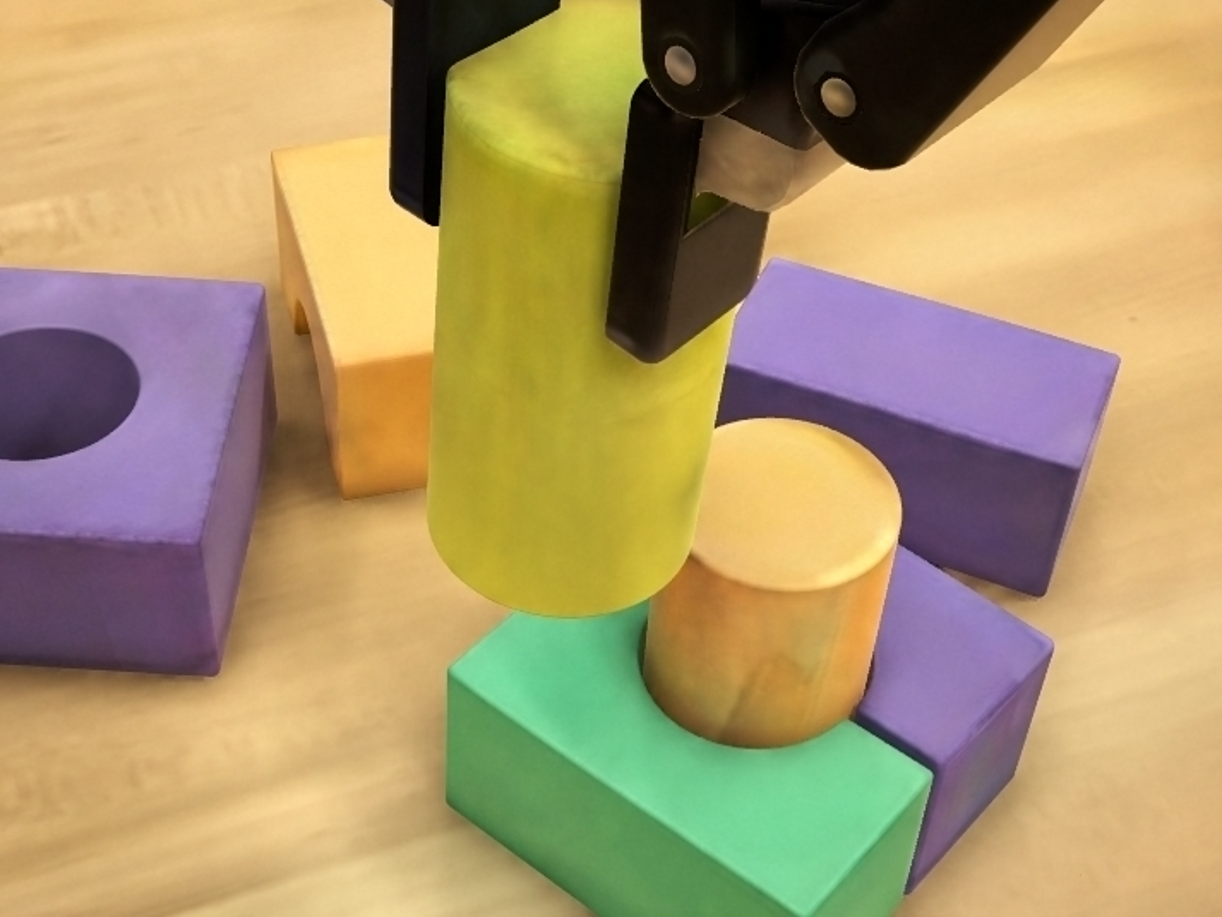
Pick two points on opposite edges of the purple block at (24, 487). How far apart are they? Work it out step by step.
Real span ≈ 8.3 cm
Edge pixels: (14, 664), (38, 269)
Apparent span = √((38 - 14)² + (664 - 269)²) = 396 px
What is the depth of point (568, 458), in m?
0.244
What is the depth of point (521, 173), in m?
0.216
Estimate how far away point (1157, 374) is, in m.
0.454
